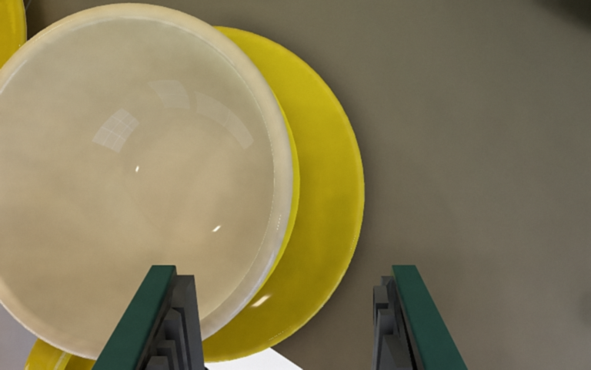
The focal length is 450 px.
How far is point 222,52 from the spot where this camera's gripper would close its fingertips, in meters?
0.07

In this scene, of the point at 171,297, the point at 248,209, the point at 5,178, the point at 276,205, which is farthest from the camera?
the point at 248,209

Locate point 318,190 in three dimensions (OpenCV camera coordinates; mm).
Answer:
(8, 2, 166)

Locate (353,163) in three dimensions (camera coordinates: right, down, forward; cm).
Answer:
(2.0, -0.8, 15.7)

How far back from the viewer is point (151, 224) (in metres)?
0.17

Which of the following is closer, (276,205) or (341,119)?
(276,205)

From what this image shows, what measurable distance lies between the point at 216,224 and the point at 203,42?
0.235ft

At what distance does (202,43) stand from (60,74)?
0.164 feet

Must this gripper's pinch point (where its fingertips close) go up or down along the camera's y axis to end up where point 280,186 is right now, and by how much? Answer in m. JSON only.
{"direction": "up", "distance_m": 0.025}

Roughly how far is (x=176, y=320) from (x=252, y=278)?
4.6 centimetres

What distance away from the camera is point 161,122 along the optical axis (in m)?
0.17

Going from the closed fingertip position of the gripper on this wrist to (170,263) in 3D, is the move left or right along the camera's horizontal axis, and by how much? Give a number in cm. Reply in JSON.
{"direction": "left", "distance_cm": 4.4}

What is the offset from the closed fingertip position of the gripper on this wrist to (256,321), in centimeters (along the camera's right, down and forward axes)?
(-1.2, 2.5, 8.5)

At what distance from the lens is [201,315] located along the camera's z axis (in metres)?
0.12

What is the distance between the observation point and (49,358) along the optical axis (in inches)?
4.94

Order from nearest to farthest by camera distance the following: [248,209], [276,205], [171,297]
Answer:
[171,297] → [276,205] → [248,209]

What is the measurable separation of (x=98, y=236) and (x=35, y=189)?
1.04 inches

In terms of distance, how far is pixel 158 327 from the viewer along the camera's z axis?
63 mm

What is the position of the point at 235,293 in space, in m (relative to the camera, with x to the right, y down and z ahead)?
(-0.015, 0.027, 0.111)

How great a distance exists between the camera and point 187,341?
2.79 inches

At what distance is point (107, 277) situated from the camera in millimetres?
152

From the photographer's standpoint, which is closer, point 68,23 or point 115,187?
point 68,23

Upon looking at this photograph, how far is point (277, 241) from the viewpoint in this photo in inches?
4.31

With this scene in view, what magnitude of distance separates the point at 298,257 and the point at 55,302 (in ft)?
0.26

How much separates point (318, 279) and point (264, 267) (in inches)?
2.15

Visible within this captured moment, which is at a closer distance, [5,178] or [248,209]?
[5,178]

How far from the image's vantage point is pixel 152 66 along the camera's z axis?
0.15 metres
